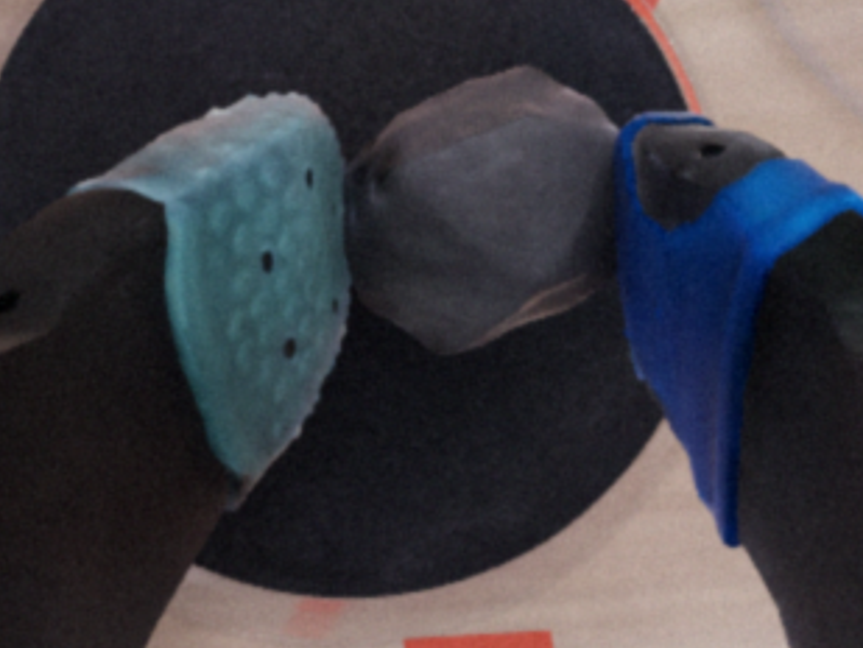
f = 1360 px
Question: Jaw opening for the grey mineral at x=462, y=258?
Answer: 25 mm.

Question: what is distance of the grey mineral at x=462, y=258 to the camera
Answer: 110 mm.

